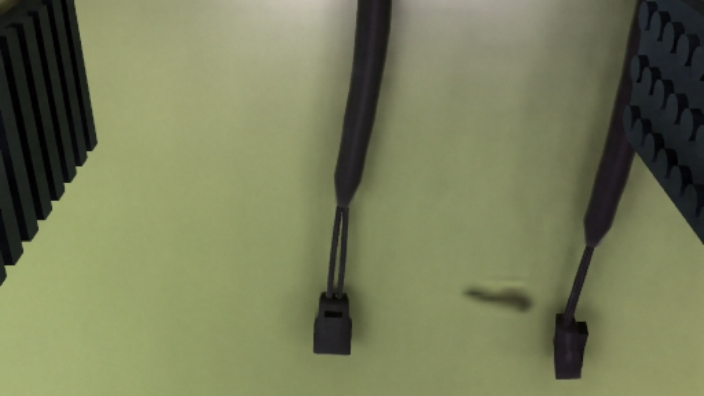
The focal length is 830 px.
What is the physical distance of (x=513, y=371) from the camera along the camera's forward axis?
200 mm

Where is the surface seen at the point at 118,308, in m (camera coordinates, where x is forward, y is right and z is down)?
(0.192, -0.054, 0.026)

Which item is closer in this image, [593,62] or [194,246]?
[593,62]

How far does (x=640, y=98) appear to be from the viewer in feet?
0.31

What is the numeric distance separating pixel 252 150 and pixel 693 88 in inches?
4.26

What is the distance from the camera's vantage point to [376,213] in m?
0.18

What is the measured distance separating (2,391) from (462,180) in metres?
0.12

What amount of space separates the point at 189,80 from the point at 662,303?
11.7 cm

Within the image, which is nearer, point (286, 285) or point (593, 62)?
point (593, 62)

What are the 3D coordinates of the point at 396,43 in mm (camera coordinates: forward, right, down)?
(162, 9, -30)

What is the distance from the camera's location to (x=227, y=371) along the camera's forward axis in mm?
201

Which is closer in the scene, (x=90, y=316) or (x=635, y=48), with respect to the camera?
(x=635, y=48)

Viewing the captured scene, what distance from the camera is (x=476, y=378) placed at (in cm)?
20.1

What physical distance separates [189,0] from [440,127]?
0.06 metres

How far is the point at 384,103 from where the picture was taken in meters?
0.17

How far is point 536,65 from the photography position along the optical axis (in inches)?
6.46

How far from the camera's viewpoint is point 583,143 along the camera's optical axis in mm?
172
